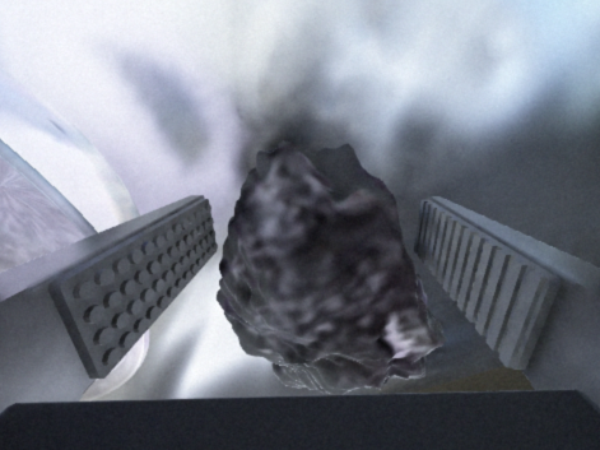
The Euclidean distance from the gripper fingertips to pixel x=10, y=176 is 13.5 cm.
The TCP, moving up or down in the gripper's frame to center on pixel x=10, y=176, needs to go 1.6 cm up.
